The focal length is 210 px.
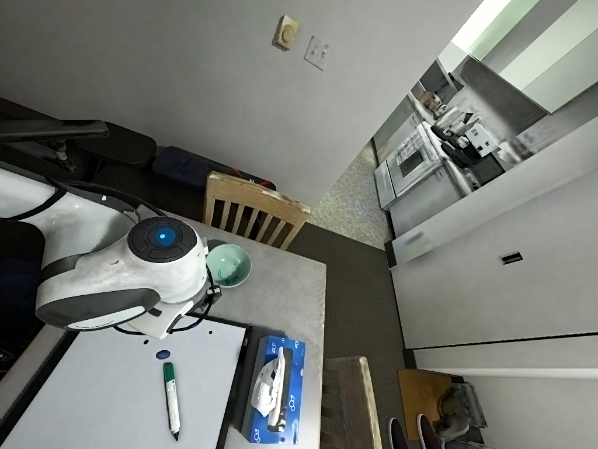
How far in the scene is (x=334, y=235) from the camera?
7.046 ft

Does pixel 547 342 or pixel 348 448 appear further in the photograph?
pixel 547 342

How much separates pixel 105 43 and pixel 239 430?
5.837 feet

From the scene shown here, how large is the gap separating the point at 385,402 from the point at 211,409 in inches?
59.22

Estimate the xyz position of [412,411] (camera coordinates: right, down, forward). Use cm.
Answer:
(83.1, 137.6, 152.2)

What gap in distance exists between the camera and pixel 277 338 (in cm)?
61.0

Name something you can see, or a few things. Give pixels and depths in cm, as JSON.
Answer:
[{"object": "shoe", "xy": [424, 424], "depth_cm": 145.6}, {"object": "blue tissue box", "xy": [280, 418], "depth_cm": 51.7}, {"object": "chair", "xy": [288, 206], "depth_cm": 86.9}, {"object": "white tissue", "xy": [262, 391], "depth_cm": 52.2}, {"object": "white marker", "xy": [173, 400], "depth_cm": 49.8}]

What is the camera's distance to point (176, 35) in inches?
40.08

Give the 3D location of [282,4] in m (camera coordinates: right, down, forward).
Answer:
(-0.070, -0.951, 0.898)

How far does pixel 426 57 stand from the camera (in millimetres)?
988

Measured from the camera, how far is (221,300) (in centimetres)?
68.6

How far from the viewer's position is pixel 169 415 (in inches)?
19.43

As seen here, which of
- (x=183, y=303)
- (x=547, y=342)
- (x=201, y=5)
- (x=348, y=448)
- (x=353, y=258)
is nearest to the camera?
(x=183, y=303)

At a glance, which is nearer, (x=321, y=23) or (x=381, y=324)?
(x=321, y=23)

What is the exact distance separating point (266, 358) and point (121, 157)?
129.6cm

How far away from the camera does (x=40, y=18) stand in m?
1.02

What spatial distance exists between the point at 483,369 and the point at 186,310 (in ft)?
5.86

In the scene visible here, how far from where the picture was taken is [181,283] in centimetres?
28.2
